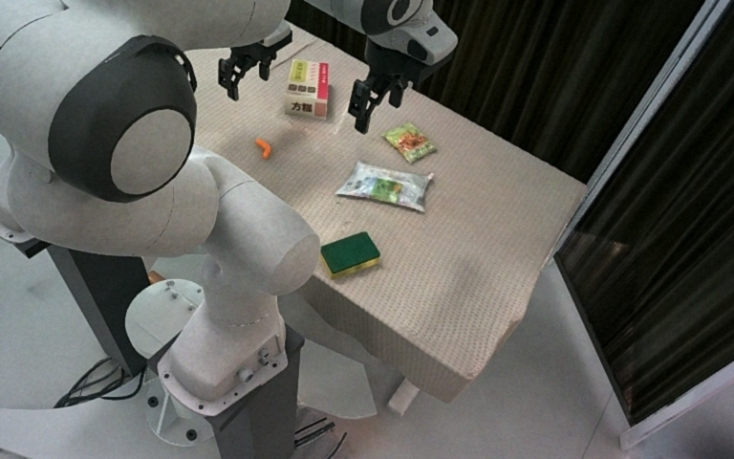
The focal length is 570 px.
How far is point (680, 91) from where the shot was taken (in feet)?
4.704

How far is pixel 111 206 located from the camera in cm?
46.7

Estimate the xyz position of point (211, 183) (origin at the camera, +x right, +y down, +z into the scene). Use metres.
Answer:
(-0.164, -0.049, 0.599)

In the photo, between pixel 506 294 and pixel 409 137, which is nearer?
pixel 506 294

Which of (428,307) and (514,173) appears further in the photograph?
(514,173)

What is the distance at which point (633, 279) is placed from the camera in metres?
1.662

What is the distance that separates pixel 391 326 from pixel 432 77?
0.921 metres

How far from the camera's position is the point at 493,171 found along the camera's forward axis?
4.403ft

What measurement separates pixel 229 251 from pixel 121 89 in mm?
334

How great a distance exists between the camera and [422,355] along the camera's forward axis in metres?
1.052

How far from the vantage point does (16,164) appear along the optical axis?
453 mm

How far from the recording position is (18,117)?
368mm

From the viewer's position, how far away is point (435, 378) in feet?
3.557

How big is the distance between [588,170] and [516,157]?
528mm

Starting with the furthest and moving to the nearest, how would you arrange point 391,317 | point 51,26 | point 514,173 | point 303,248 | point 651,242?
point 651,242 > point 514,173 > point 391,317 > point 303,248 > point 51,26

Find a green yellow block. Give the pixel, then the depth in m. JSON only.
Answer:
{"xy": [356, 259], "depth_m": 1.107}

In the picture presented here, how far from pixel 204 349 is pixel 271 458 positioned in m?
0.658

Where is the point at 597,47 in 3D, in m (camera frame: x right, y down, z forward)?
(0.605, -0.477, 1.482)
